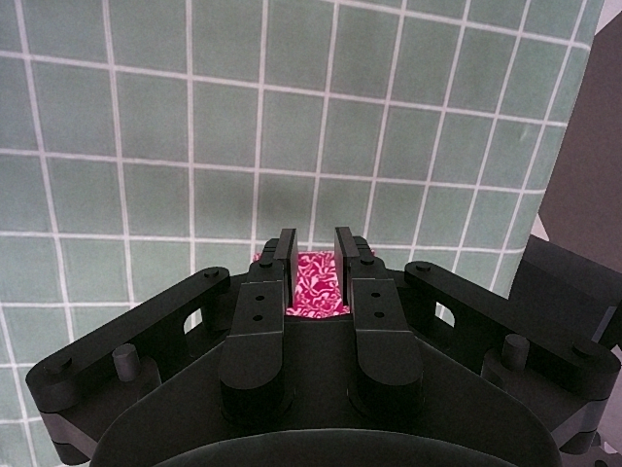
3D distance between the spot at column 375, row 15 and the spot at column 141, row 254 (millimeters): 200
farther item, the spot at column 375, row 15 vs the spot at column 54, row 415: spot at column 375, row 15
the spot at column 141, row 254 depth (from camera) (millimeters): 209
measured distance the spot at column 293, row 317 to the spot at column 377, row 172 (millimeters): 149
